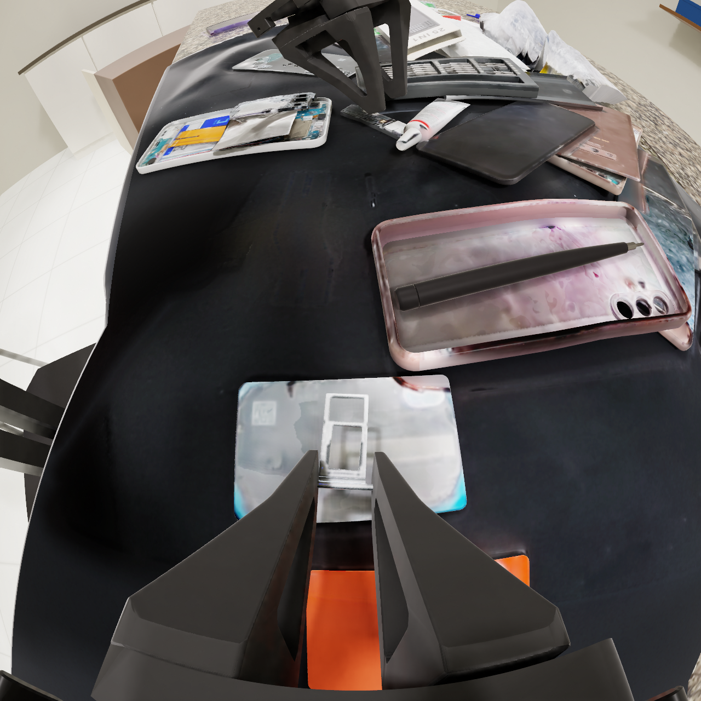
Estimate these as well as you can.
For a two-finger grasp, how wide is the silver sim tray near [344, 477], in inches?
0.6 inches

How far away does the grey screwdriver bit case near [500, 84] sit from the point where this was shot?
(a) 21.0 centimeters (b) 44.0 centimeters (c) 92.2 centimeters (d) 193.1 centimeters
(a)

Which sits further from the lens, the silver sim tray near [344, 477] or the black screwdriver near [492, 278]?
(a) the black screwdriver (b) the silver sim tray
(a)

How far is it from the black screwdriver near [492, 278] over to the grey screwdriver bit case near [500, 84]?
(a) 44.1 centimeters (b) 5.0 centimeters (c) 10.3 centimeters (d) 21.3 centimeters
(d)

